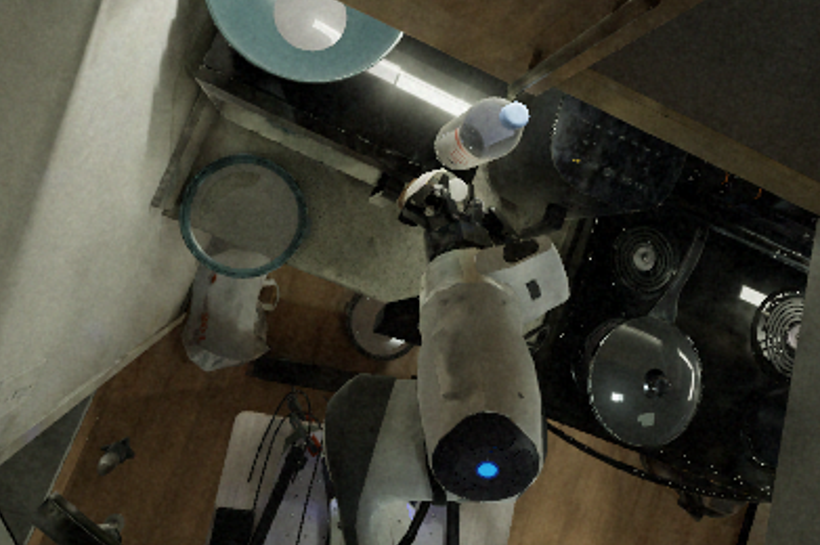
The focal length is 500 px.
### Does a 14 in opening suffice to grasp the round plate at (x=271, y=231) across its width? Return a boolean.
True

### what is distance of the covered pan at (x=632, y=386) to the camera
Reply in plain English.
Estimated at 39.9 in.

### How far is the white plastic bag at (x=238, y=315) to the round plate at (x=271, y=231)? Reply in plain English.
Best guess: 24.6 in.

